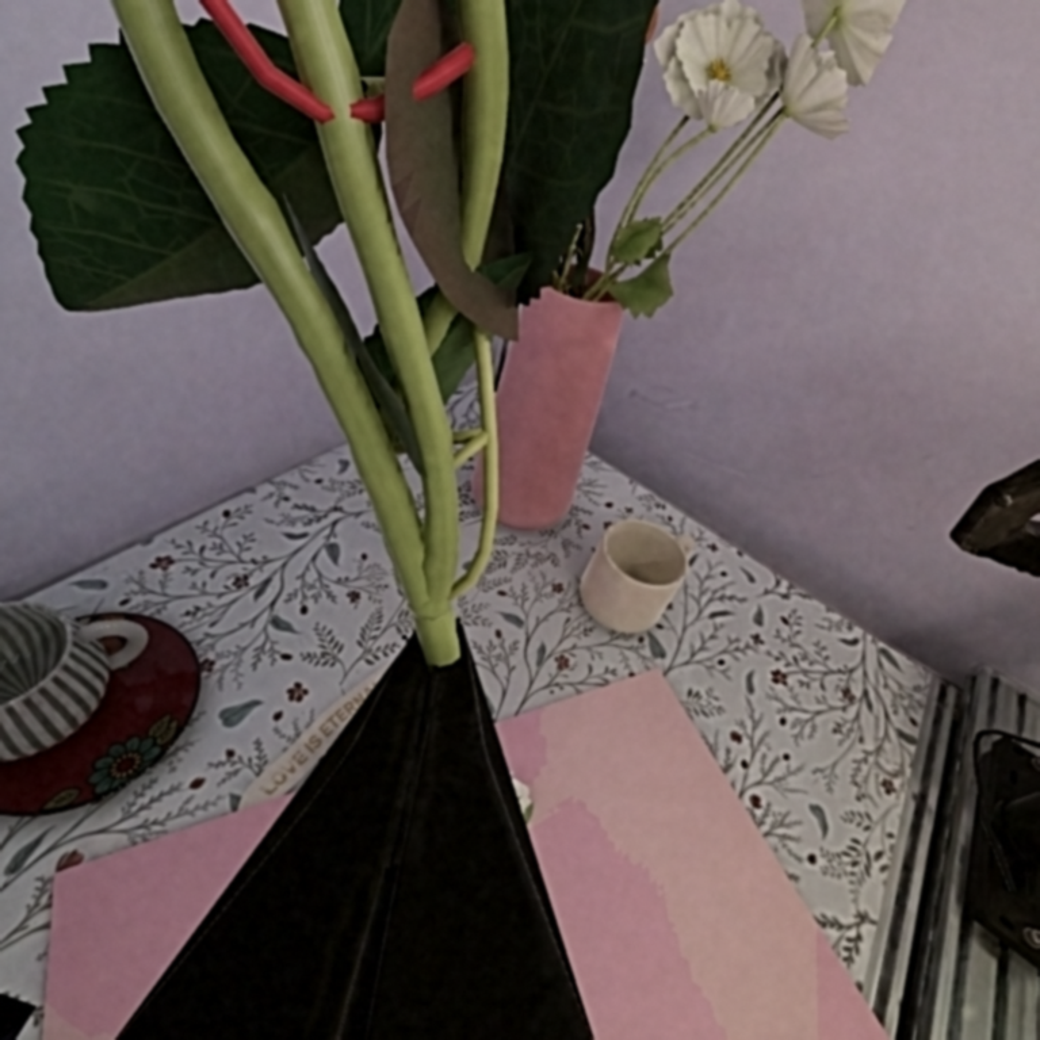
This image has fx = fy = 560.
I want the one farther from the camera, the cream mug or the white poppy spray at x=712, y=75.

cream mug

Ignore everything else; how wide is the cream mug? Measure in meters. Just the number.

0.088

